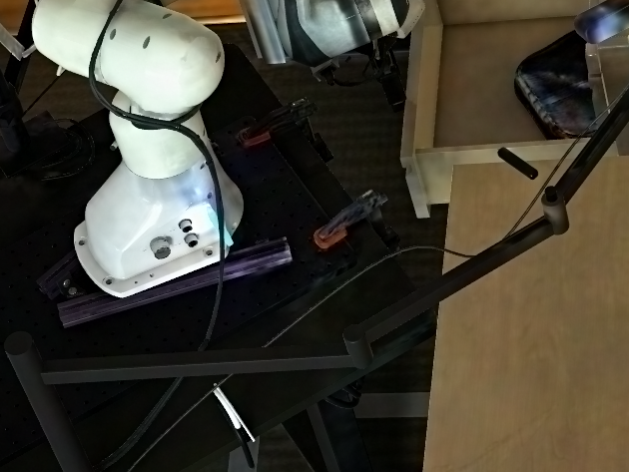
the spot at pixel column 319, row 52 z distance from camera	4.1 m
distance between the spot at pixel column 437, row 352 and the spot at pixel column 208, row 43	0.5 m
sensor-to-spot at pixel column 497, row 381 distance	3.7 m
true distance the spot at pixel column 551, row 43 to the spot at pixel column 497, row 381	0.9 m
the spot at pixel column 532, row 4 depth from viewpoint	4.6 m
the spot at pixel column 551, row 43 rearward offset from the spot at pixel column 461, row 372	0.8 m
